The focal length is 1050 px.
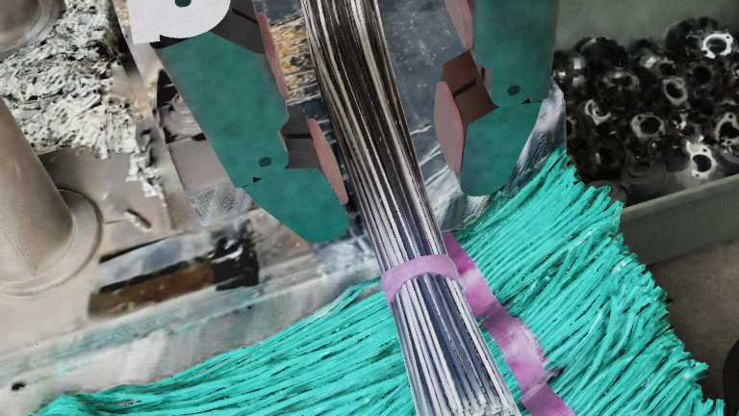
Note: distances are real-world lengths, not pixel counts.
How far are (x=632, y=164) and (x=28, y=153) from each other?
3.663 feet

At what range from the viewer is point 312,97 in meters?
0.506

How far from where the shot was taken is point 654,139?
57.07 inches

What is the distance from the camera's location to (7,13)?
547 millimetres

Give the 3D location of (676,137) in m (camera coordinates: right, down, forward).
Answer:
(0.422, -0.097, 1.443)

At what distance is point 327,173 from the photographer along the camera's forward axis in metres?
0.397

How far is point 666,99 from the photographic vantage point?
1535mm

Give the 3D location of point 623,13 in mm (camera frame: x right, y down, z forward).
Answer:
(390, -300, 1618)

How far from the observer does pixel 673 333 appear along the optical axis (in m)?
0.438

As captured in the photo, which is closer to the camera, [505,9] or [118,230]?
[505,9]

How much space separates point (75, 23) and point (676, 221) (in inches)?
39.97

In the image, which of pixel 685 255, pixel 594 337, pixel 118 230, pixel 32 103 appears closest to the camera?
pixel 594 337

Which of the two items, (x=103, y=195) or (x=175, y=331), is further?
(x=103, y=195)

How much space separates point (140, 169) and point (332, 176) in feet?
0.434

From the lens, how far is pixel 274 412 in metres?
0.436

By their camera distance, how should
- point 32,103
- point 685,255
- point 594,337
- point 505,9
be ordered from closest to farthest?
point 505,9, point 594,337, point 32,103, point 685,255

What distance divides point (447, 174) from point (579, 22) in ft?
3.988

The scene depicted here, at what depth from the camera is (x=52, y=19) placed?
22.49 inches

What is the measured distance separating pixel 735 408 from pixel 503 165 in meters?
0.744

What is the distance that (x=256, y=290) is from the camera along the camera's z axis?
44.4 centimetres

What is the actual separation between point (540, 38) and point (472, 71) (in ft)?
0.145

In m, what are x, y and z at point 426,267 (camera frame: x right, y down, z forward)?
(0.022, 0.023, 0.403)

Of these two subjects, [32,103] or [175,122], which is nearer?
[175,122]
